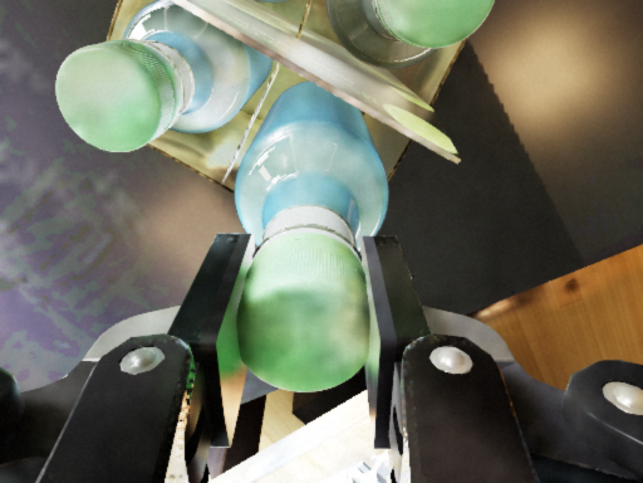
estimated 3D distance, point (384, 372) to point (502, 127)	25 cm.
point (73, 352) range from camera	36 cm.
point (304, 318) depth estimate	8 cm.
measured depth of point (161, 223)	31 cm.
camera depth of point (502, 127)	28 cm.
